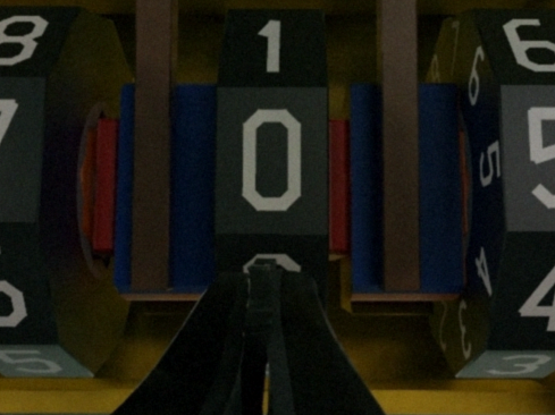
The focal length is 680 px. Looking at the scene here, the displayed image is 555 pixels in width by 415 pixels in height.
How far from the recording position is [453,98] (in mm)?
117

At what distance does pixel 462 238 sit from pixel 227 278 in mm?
52

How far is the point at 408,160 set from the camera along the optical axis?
10.8cm

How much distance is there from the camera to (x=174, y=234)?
11.3 cm

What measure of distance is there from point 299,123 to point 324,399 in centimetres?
4.9

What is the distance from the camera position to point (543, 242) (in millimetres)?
93

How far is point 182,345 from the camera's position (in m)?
0.062

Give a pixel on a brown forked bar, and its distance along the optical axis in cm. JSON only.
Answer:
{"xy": [153, 243], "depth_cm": 10.8}

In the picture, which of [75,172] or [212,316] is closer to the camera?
[212,316]

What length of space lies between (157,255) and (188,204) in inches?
0.47

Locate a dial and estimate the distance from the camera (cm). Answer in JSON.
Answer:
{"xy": [258, 93], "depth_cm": 9.5}

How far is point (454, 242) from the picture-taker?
0.114 m

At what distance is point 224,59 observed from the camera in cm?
10.0

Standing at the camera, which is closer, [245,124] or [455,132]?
[245,124]

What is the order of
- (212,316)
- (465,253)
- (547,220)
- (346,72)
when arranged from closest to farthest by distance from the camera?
(212,316) → (547,220) → (465,253) → (346,72)

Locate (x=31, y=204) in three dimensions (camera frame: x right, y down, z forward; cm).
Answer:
(-3.4, 0.0, 9.4)

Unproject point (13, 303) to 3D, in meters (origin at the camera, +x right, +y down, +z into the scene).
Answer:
(-0.038, 0.014, 0.100)

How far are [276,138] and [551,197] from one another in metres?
0.039

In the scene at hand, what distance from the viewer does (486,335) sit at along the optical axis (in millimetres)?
101
